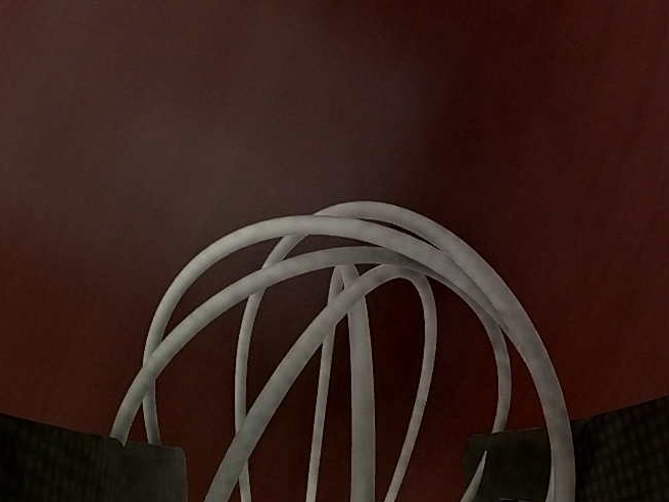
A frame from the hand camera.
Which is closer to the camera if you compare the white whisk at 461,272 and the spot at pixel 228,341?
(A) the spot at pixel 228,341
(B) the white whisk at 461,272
B
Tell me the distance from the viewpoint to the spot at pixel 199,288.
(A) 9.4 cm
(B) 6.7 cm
A
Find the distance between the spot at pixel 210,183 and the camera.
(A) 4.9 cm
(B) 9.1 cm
B
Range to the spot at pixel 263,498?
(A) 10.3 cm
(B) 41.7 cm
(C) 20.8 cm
A
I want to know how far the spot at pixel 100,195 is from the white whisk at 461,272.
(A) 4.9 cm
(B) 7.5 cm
B
